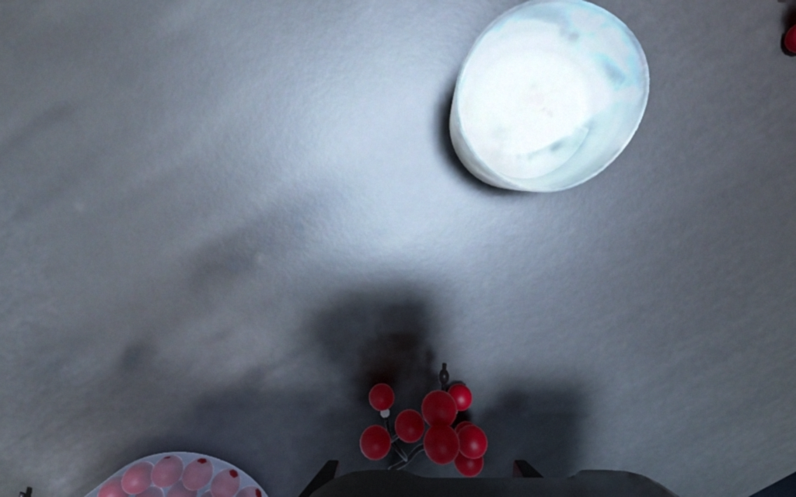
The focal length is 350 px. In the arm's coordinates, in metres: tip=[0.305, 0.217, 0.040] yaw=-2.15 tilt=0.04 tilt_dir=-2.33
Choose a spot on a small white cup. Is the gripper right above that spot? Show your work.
Small white cup: at (570, 116)
Spot straight below the gripper: (416, 407)
Error right in the image ≈ 0.055 m
Error up in the image ≈ 0.134 m
Image right, in the arm's axes = (cos(yaw), sin(yaw)) = (cos(-2.15), sin(-2.15)) = (-0.547, -0.837)
Image up, in the arm's axes = (-sin(yaw), cos(yaw)) = (0.837, -0.547)
Move = error right × image right + error up × image up = 0.055 × (-0.547, -0.837) + 0.134 × (0.837, -0.547) = (0.082, -0.119) m
New position = tip + move = (0.305, 0.217) + (0.082, -0.119) = (0.387, 0.098) m
Distance to move = √(0.082² + (-0.119)²) = 0.145 m
Lined up (within 0.02 m)? 0.145 ≥ 0.02, so no
